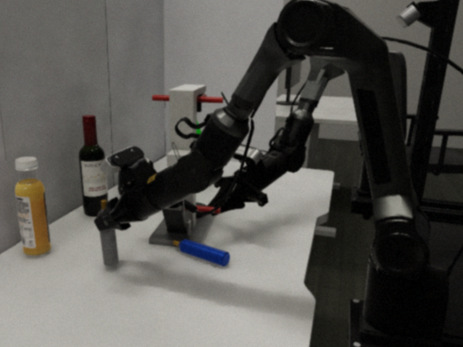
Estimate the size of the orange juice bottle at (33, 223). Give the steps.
Physical span ≈ 17.0 cm
Opposite edges: (27, 169), (37, 255)
Apparent span = sqrt((37 - 27)^2 + (255 - 169)^2) = 87 px
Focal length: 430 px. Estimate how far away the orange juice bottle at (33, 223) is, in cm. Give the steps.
Distance = focal length * physical span / apparent span = 430 * 17.0 / 87 = 84.0 cm
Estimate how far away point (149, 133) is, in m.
1.451
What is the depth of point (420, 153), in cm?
78.3
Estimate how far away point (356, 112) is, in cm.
50.1
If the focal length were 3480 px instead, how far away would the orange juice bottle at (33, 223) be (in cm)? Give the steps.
Distance = focal length * physical span / apparent span = 3480 * 17.0 / 87 = 680.0 cm
